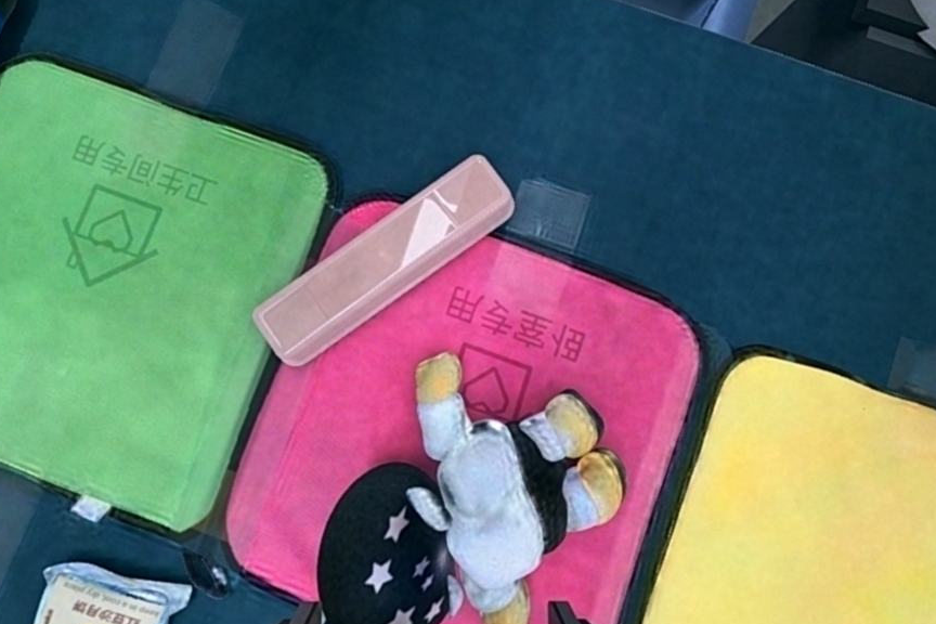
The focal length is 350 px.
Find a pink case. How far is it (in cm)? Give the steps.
Location: (359, 283)
Opposite edges: (267, 342), (499, 177)
Apparent size = √((499 - 267)² + (342 - 177)²) = 285 px
Actual size ≈ 18.9 cm
Depth = focal length · actual size / apparent size = 350 · 18.9 / 285 = 23.2 cm
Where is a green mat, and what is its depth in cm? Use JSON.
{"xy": [131, 400], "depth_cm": 25.6}
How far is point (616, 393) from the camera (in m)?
0.252
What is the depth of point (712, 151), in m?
0.266
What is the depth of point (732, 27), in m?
0.636
